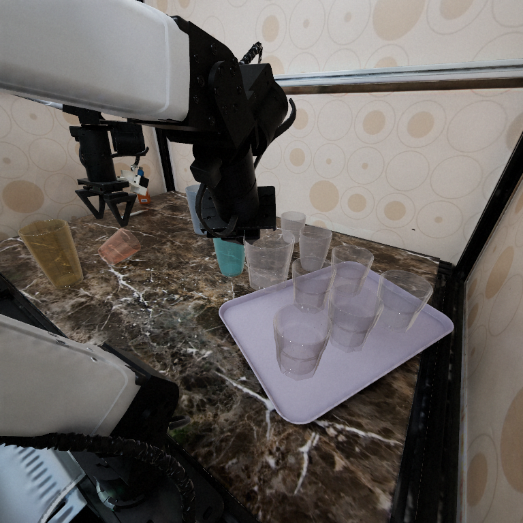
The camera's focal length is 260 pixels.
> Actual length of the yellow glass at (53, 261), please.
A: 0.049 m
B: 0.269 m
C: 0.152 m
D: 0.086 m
C: 0.152 m
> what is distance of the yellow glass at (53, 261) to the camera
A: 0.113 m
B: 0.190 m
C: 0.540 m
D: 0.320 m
C: 0.540 m
